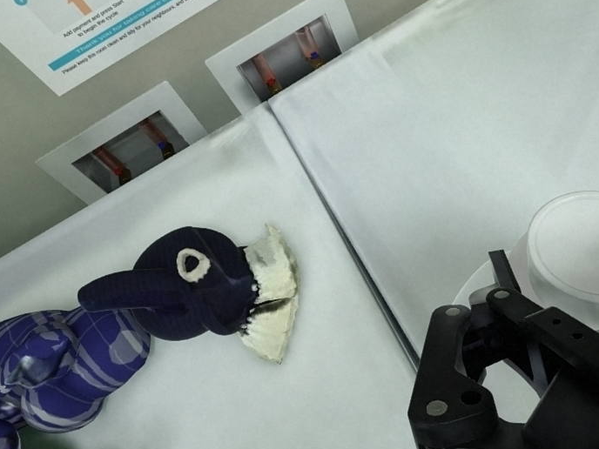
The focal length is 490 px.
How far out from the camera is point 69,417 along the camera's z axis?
547 mm

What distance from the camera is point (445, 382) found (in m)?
0.152

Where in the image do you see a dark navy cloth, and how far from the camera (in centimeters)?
[205,267], 52.0 centimeters

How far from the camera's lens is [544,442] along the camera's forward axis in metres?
0.128

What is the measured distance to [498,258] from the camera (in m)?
0.215

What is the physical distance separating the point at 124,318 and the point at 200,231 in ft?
0.419

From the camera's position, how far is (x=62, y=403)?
53.8cm

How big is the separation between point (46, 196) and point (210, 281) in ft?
1.876

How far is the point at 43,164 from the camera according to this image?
0.879 m

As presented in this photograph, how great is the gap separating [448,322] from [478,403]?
41 millimetres

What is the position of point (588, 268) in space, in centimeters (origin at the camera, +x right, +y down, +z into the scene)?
(10.3, 1.4, 17.8)

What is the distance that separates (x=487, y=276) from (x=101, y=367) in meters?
0.442

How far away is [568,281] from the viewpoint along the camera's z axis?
0.581 ft

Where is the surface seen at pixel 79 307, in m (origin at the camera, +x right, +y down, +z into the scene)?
(-0.253, 0.090, 0.589)

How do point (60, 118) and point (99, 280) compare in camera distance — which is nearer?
point (99, 280)

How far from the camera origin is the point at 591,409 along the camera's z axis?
0.432 feet
